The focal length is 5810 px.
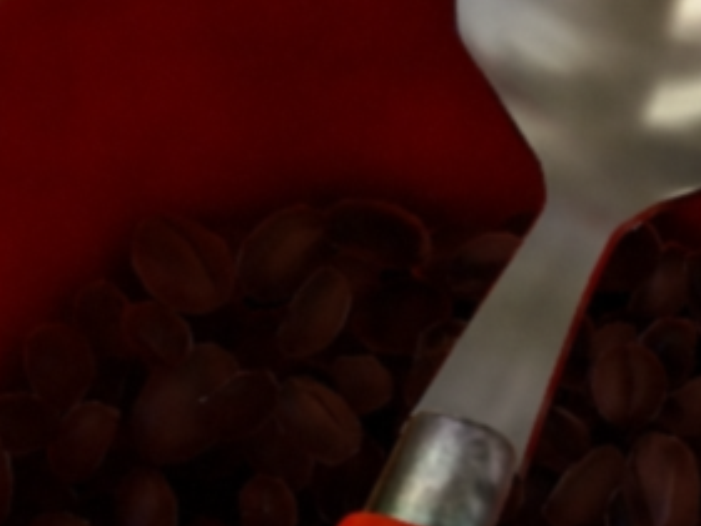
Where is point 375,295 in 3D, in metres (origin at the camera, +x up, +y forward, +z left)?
(-0.003, 0.549, -0.002)

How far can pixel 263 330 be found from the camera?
54.9 centimetres

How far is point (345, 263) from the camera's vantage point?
549mm

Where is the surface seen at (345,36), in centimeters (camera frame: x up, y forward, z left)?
(2.1, 54.8, 0.0)

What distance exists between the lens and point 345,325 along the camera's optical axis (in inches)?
21.69

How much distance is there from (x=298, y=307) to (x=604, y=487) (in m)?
0.033

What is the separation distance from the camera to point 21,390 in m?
0.547

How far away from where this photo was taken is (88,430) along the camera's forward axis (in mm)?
536

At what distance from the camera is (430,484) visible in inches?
19.05

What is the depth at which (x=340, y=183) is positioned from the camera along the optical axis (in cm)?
55.5

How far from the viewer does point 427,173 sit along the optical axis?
1.824ft

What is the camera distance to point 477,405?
0.494 metres

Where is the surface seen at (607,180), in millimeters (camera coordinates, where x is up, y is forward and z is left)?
(7, 518, -23)
